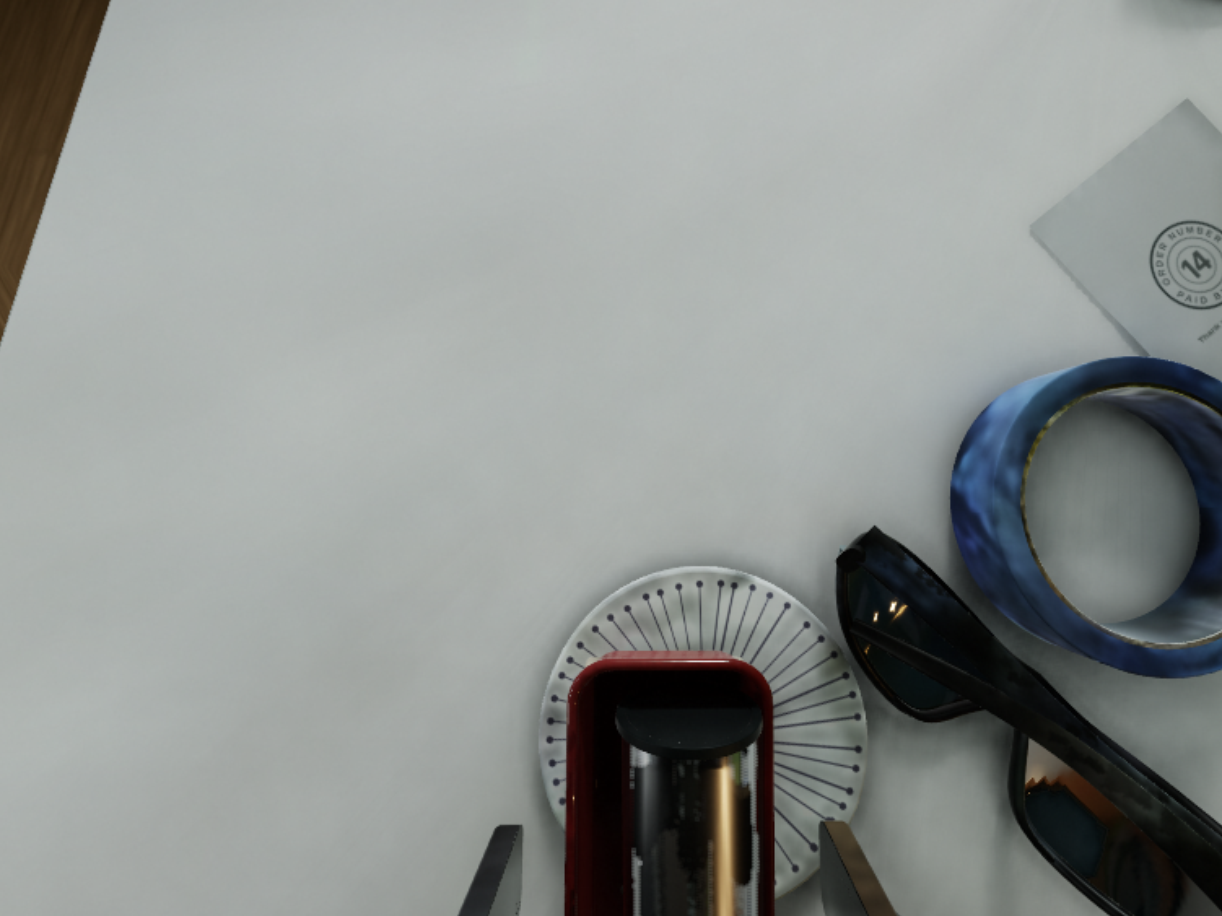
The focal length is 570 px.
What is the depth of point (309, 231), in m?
0.21
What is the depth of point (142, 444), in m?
0.20
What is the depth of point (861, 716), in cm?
17.9
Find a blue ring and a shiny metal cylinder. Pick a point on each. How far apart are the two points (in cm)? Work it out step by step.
Blue ring: at (1203, 625), depth ≈ 17.2 cm
Shiny metal cylinder: at (692, 840), depth ≈ 12.2 cm
Offset across the image ≈ 16.0 cm
Depth offset = 17.2 − 12.2 = 5.0 cm
Straight-line distance = √(offset across the image² + depth offset²) = √(16.0² + 5.0²) = 16.8 cm
